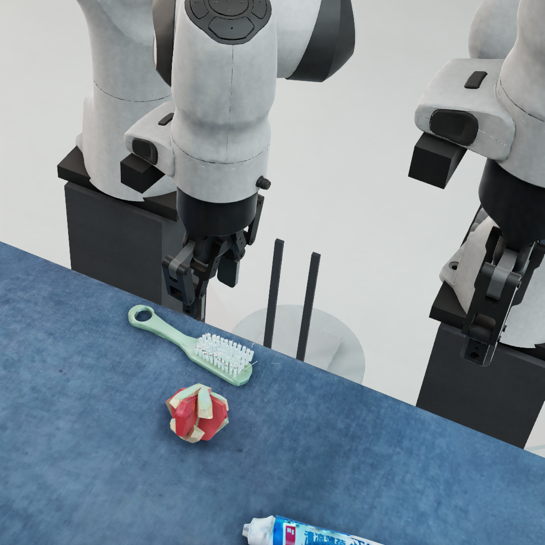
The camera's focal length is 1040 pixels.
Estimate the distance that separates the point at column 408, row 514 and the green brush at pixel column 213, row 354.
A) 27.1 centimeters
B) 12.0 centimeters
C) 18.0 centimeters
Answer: A
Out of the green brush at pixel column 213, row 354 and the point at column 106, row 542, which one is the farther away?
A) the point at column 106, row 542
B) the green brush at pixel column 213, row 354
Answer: B
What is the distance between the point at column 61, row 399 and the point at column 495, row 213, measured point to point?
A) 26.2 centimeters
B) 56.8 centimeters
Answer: B
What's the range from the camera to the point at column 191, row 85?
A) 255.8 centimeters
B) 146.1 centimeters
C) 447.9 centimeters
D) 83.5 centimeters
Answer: D
